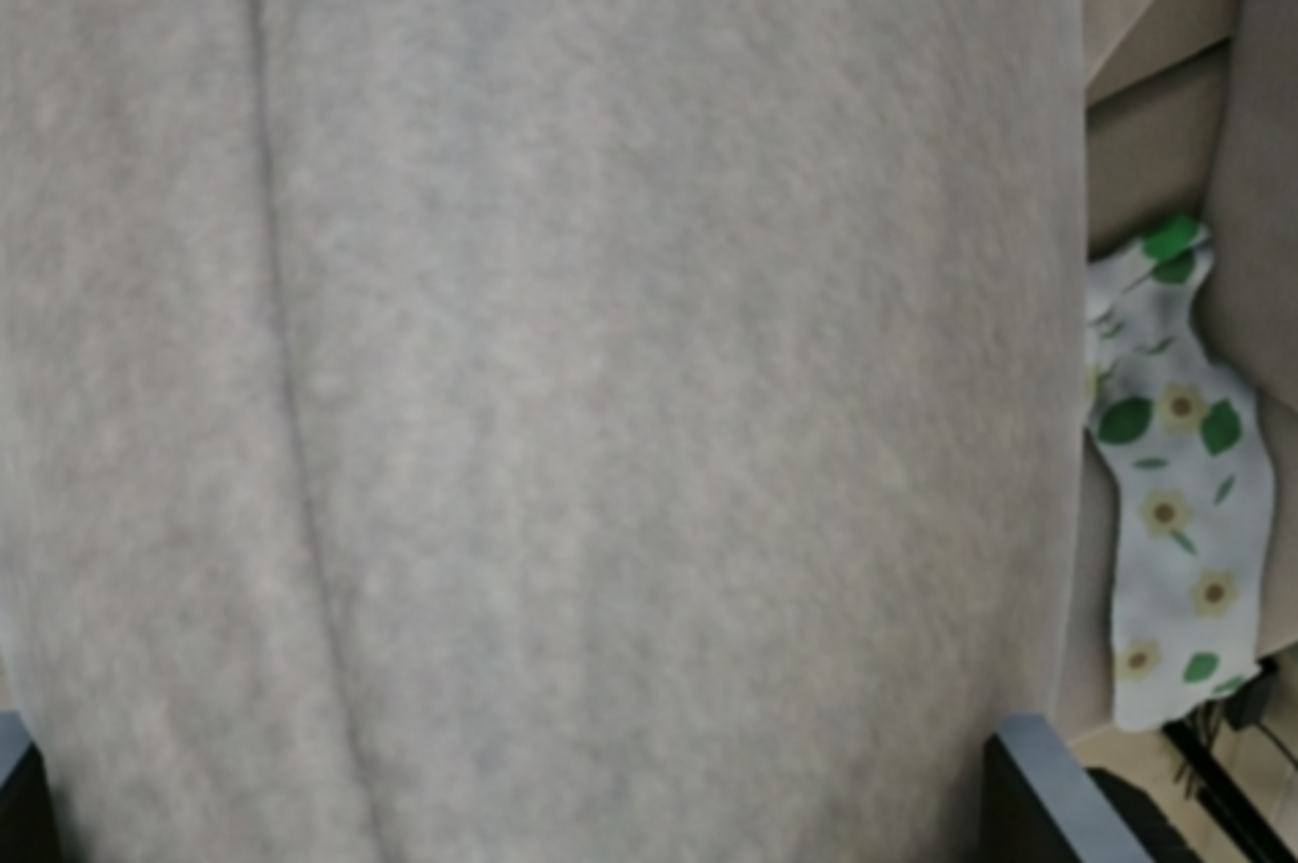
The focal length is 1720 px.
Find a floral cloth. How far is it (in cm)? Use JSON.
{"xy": [1176, 476], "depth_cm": 113.3}
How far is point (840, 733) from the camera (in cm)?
11.8
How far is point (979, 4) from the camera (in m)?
0.148
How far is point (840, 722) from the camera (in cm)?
11.9
